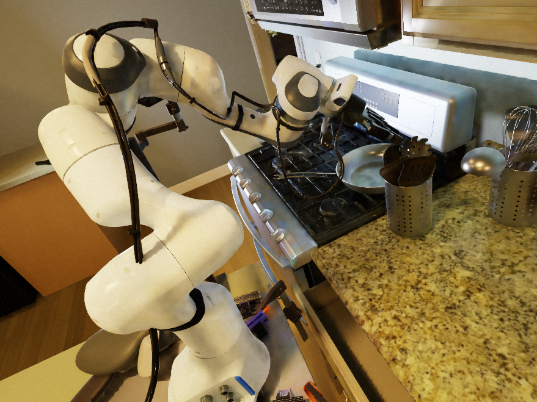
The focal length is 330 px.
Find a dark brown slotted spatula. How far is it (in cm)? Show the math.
Location: (428, 161)
Edges: (401, 171), (432, 171)
Span in pixels = 432 - 401 = 31 px
True span: about 7.6 cm
Distance from the camera = focal length * true span / span in pixels = 330 * 7.6 / 31 = 80.9 cm
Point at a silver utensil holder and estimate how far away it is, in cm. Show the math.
Location: (422, 214)
Edges: (386, 209), (431, 205)
Span in pixels = sqrt((431 - 386)^2 + (209 - 205)^2) = 45 px
True span: about 11.5 cm
Distance from the camera = focal length * true span / span in pixels = 330 * 11.5 / 45 = 84.3 cm
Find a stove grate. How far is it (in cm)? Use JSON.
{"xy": [333, 203], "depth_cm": 108.3}
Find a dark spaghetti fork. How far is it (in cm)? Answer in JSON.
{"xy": [416, 144], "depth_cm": 87.3}
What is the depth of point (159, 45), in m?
0.573
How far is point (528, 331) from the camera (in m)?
0.651
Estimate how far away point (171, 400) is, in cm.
67.7
